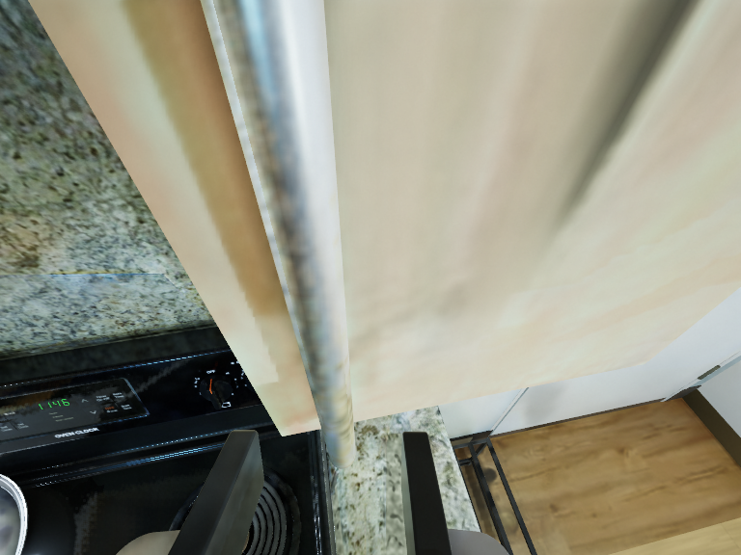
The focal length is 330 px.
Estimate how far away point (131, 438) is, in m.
0.645
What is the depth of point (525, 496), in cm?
141.8
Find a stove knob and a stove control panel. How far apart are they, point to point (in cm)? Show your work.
Stove knob: pixel (223, 390), depth ≈ 54.0 cm
Stove control panel: pixel (53, 415), depth ≈ 52.1 cm
Difference across the image ≈ 25.8 cm
Depth difference = 54.0 - 52.1 = 1.9 cm
Straight-line distance = √(difference across the image² + depth difference²) = √(25.8² + 1.9²) = 25.9 cm
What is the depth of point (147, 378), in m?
0.514
